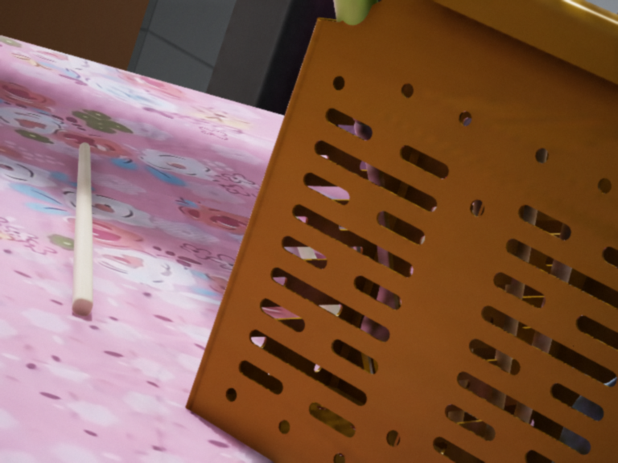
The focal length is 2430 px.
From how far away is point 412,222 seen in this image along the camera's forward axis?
71.0 centimetres

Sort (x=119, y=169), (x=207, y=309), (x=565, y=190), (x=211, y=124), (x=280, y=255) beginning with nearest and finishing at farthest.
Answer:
1. (x=565, y=190)
2. (x=280, y=255)
3. (x=207, y=309)
4. (x=119, y=169)
5. (x=211, y=124)

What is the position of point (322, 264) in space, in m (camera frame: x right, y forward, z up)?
(0.004, 0.785, -0.011)

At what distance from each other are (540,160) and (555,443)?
8.4 centimetres

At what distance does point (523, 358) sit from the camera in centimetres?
68.7

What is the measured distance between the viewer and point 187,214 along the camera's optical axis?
994 mm

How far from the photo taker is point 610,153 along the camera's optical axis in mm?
670

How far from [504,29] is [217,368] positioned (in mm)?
152

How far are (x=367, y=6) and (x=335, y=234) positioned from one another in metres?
0.094

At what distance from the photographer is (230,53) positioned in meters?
1.435

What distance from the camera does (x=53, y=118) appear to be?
1076 mm

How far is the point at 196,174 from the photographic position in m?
1.064

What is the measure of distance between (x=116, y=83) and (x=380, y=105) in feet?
1.576

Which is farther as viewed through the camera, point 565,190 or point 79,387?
point 79,387

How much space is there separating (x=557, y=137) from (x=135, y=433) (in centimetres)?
15.5

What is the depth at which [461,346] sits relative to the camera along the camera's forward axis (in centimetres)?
69.9

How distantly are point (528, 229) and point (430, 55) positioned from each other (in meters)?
0.061

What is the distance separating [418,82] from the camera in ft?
2.325

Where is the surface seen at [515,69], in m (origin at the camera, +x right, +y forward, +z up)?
(0.058, 0.688, 0.046)

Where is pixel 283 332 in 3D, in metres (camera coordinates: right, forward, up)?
(-0.008, 0.738, -0.031)

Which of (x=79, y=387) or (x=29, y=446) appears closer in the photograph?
(x=29, y=446)

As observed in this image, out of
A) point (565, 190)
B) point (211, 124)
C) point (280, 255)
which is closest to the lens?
point (565, 190)

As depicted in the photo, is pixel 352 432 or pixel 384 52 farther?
pixel 352 432
